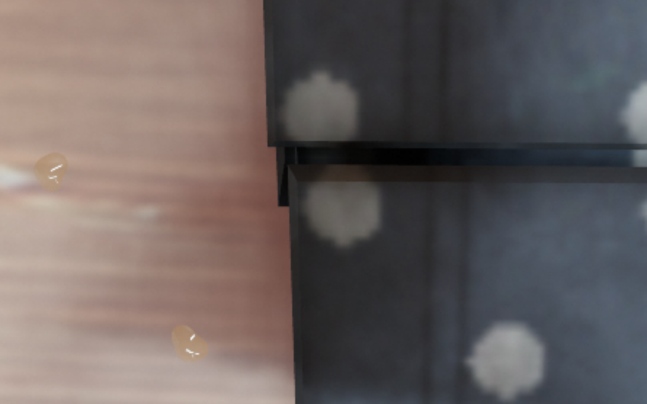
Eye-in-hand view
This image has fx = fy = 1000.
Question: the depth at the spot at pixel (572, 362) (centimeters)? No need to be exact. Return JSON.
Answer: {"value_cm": 11}

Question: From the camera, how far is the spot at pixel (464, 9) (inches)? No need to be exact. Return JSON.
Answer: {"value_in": 4}

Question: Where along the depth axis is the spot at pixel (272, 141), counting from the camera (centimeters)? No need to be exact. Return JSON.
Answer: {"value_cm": 11}

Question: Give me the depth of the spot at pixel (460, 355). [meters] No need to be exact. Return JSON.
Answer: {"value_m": 0.11}

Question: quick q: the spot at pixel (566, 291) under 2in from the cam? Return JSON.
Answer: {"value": false}

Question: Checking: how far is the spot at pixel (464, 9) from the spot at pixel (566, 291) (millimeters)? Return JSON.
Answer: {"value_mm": 32}

